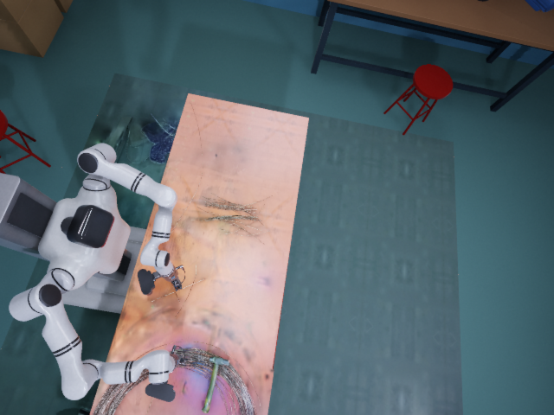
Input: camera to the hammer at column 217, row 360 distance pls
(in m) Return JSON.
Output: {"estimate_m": 1.4}
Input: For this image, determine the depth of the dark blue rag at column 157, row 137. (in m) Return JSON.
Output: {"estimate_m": 2.5}
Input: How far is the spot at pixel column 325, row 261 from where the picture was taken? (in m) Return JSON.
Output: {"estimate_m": 2.4}
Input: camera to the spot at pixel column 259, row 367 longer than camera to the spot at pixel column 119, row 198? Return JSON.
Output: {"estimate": false}
